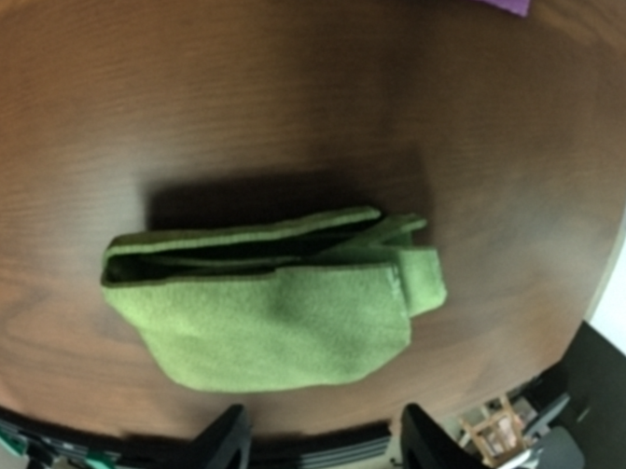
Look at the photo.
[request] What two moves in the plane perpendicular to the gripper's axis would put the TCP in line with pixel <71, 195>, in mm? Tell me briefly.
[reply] The gripper should go 142 mm left and 67 mm up.
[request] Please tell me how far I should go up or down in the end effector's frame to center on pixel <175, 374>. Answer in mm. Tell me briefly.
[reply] Go 51 mm down.
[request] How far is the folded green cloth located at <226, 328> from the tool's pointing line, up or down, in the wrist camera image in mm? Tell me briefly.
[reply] That's 8 mm up, gripper frame.
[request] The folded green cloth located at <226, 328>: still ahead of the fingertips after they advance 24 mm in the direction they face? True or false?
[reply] True
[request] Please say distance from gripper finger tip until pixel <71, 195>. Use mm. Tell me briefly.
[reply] Distance is 167 mm.
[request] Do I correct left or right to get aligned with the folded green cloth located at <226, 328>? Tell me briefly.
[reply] Left.
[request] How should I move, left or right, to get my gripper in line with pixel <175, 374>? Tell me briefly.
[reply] That's left.
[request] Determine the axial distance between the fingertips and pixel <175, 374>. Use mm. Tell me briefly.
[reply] Roughly 62 mm.
